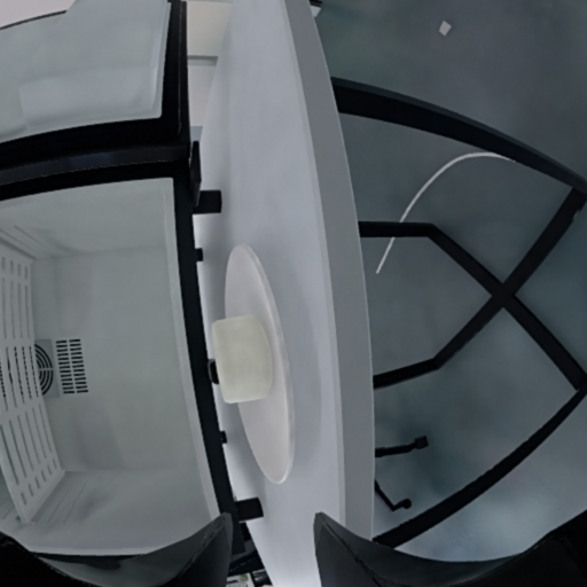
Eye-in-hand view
### How far apart, point to point, are the white plate @ (267,444) and pixel (153,544)?
8.3 inches

### Who's closer to the camera, the white slotted shelf @ (10,343) or the pale cream rounded block @ (243,361)?
the pale cream rounded block

### Is the camera closer to the white plate @ (267,444) than to pixel (56,461)?
yes

### From where this photo was taken, how far away is pixel (124,227)?
14.3 inches

### Is it the case that pixel (153,544) is closer to the camera than pixel (102,459)?
yes

